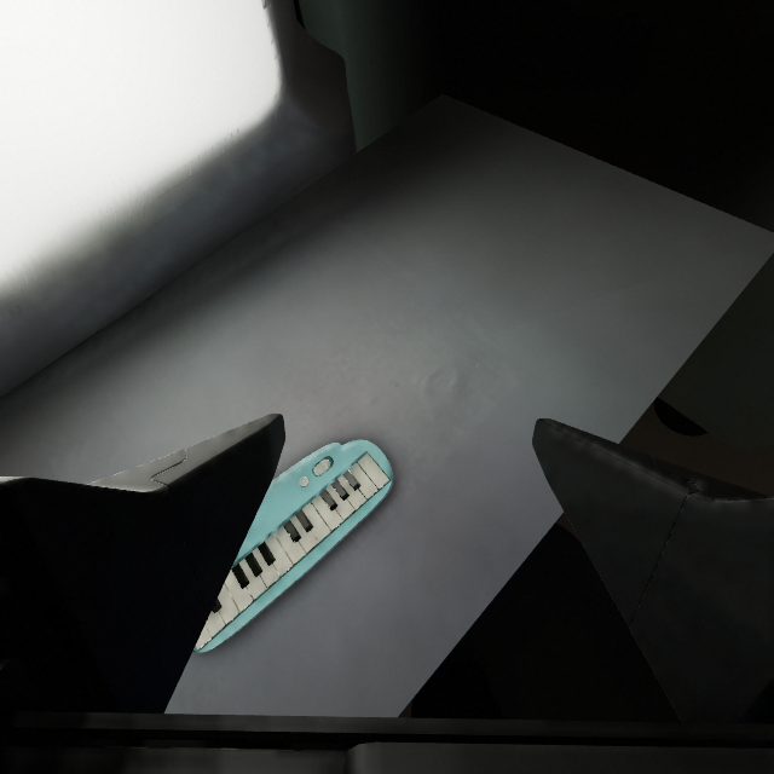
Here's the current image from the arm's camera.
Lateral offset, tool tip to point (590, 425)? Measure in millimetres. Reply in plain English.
Compared with the fingertips, point (590, 425) sits off to the side by 211 millimetres right.

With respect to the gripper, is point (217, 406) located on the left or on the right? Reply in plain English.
In the photo, point (217, 406) is found to the left of the gripper.

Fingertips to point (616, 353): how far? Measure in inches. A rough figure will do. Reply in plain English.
From the fingertips, the distance to point (616, 353) comes to 15 inches.

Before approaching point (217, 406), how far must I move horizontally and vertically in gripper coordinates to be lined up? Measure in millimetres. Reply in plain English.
Aligning the claw with point (217, 406) in gripper coordinates takes 221 millimetres left and 114 millimetres down.

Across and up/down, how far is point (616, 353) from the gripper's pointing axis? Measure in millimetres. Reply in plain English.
The in-plane displacement from the gripper axis to point (616, 353) amounts to 259 millimetres right and 45 millimetres down.

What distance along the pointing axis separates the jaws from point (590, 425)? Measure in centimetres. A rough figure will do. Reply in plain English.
Looking down the gripper's axis, the fingertips are behind point (590, 425) by 21 centimetres.

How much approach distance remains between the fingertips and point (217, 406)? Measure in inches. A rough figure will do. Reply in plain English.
Depth-wise, along the approach, point (217, 406) lies in front of the fingers by 10 inches.

